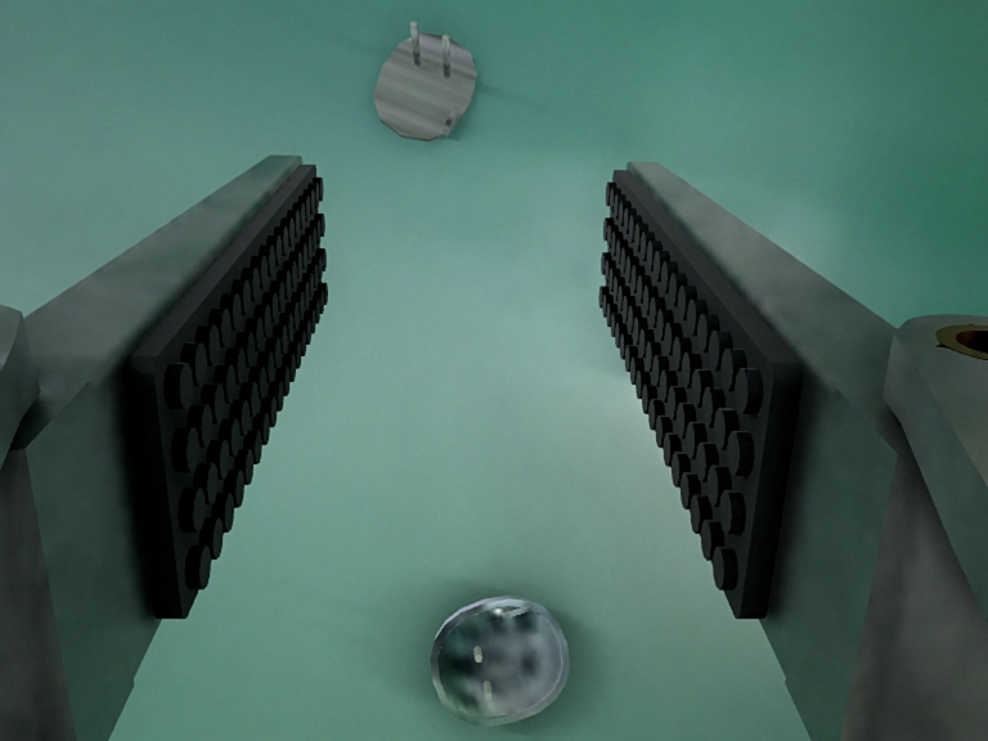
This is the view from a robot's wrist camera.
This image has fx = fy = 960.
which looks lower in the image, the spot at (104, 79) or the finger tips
the finger tips

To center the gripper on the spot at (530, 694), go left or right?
right

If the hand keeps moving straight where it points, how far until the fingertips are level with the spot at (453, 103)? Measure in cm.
around 9.7 cm

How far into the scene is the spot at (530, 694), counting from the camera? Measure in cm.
around 18.6 cm

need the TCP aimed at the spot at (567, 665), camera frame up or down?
down

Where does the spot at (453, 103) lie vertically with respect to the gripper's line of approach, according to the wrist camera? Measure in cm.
up: 0.7 cm

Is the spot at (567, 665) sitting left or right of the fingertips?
right

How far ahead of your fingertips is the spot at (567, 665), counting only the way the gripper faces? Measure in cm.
around 2.2 cm

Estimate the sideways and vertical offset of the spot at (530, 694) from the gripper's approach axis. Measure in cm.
right: 1.2 cm and down: 9.5 cm

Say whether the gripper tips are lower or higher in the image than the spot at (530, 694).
higher

